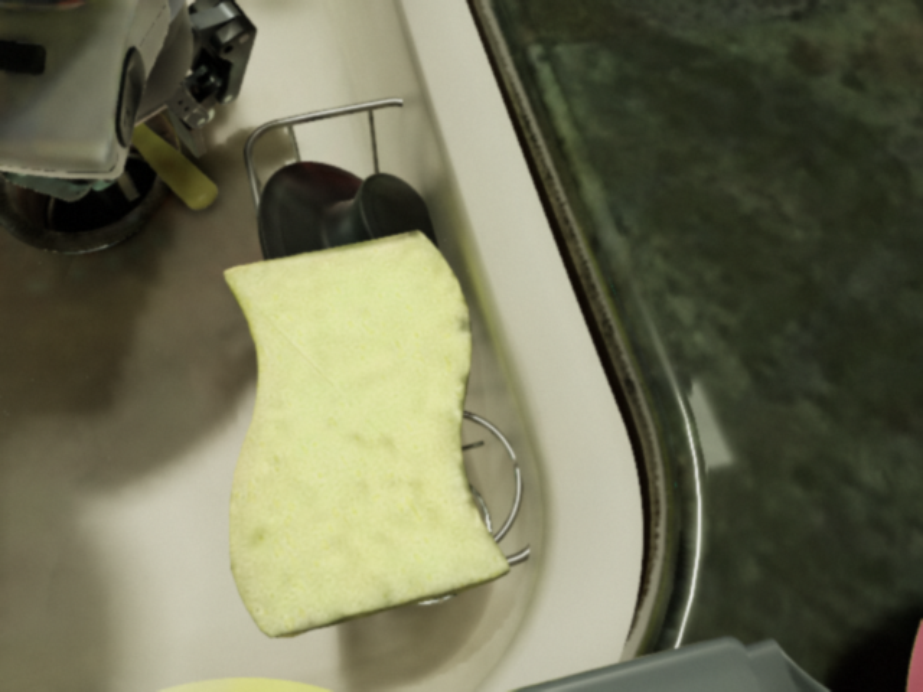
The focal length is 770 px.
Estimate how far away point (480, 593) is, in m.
0.336
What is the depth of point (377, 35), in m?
0.321
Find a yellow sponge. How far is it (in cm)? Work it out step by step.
Position in the image: (339, 353)
Opposite edges: (320, 251), (377, 613)
Size in pixels = √((377 − 320)² + (613 − 251)²) = 366 px
Actual size ≈ 11.6 cm
Depth = focal length × actual size / size in pixels = 770 × 11.6 / 366 = 24.4 cm
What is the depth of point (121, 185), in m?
0.424
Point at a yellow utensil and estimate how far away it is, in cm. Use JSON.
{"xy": [152, 144], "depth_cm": 46.5}
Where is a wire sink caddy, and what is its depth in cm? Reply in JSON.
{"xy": [315, 116], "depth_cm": 29.7}
